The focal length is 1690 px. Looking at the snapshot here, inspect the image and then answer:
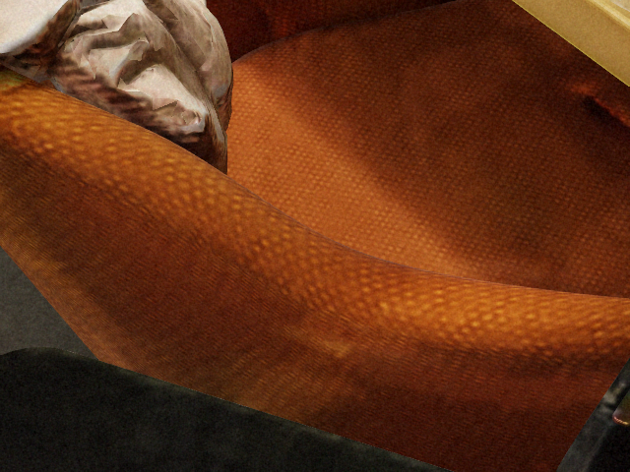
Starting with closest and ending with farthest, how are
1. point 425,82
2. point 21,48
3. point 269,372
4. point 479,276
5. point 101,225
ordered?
point 21,48
point 101,225
point 269,372
point 479,276
point 425,82

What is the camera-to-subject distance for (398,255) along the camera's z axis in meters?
1.014

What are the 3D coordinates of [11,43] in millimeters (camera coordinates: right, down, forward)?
(-110, -70, 611)

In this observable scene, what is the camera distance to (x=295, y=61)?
1168mm

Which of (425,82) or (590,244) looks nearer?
(590,244)

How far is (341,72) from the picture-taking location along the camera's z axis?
115.3 cm

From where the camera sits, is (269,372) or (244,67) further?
(244,67)

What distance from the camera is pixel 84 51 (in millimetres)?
634

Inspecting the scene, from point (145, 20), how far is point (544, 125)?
50.9cm

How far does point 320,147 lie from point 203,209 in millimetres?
439

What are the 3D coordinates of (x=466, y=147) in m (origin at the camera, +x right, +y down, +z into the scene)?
(0.098, -0.057, 1.088)

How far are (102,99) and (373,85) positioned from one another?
0.505 m

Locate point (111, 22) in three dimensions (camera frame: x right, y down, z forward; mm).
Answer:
(-77, -81, 635)

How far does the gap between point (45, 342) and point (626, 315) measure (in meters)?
0.961

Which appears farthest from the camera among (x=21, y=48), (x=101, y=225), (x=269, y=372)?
(x=269, y=372)

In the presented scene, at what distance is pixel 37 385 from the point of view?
0.490 m

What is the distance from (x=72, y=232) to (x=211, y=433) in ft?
0.720

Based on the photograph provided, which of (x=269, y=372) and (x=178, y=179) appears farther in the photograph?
(x=269, y=372)

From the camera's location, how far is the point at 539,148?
1.085 meters

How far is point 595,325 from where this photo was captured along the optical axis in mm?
692

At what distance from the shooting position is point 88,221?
2.188ft

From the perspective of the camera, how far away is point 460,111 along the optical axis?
1.115 metres

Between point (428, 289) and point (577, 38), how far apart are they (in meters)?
0.120
